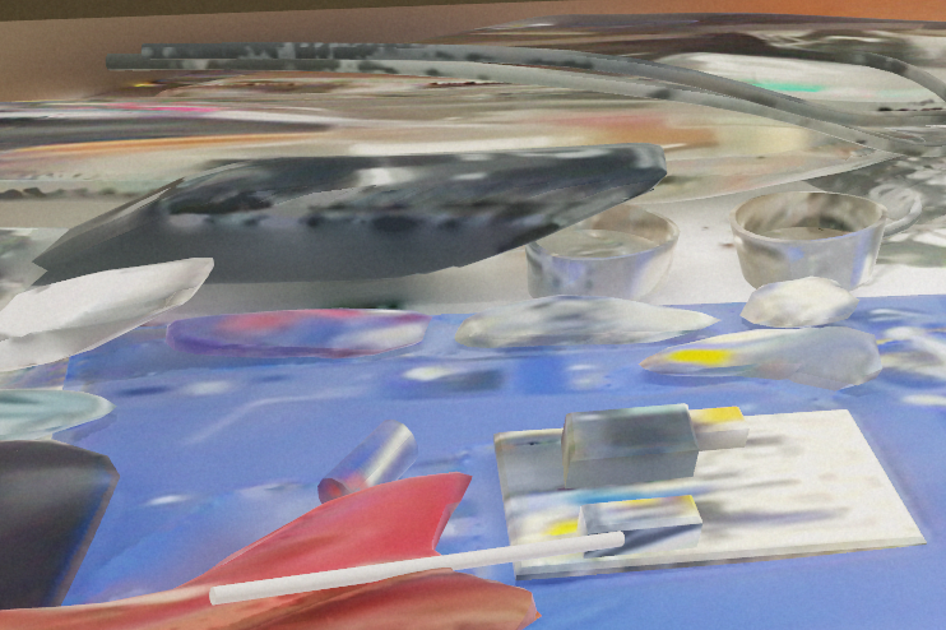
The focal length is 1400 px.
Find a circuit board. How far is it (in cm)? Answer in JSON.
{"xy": [638, 469], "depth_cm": 55.5}
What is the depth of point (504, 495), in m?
0.553
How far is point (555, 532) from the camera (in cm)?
52.8
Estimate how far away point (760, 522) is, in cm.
53.2
